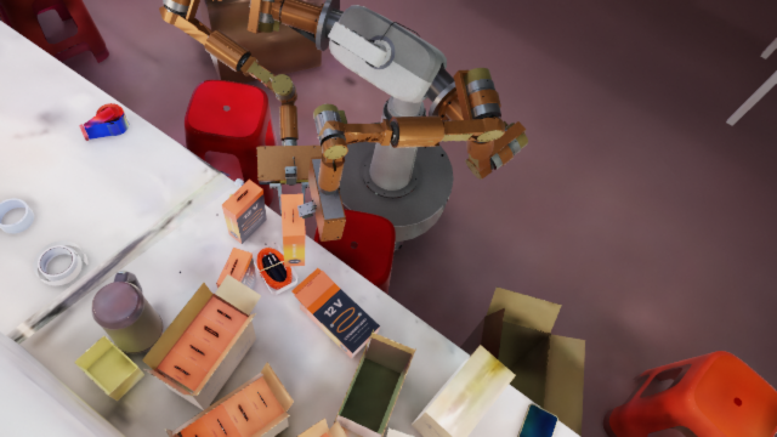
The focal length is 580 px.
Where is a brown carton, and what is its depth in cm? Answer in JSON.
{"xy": [209, 384], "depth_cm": 141.5}
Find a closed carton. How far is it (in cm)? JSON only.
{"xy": [457, 396], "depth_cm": 140.5}
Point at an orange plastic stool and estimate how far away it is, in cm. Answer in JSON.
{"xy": [705, 375], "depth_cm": 202.5}
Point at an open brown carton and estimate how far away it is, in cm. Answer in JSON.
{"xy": [386, 358], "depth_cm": 154.9}
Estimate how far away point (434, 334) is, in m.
1.681
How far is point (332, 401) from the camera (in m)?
1.556
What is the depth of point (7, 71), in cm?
193.8
